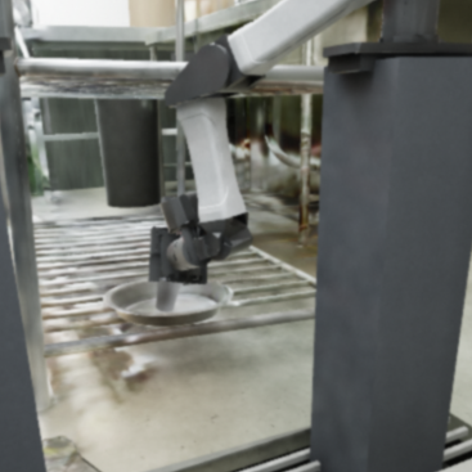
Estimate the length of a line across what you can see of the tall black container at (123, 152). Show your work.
Actual size ~ 30.1 cm
Edge pixels: (101, 153), (159, 151)
Size in pixels = sqrt((159 - 101)**2 + (153 - 151)**2) = 58 px
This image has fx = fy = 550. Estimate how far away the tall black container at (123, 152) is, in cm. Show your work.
Depth = focal length * actual size / size in pixels = 550 * 30.1 / 58 = 285.4 cm
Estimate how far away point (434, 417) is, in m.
0.775
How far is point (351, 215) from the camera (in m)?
0.694
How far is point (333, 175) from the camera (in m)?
0.715
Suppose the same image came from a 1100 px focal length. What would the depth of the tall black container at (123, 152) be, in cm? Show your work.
Depth = focal length * actual size / size in pixels = 1100 * 30.1 / 58 = 570.9 cm
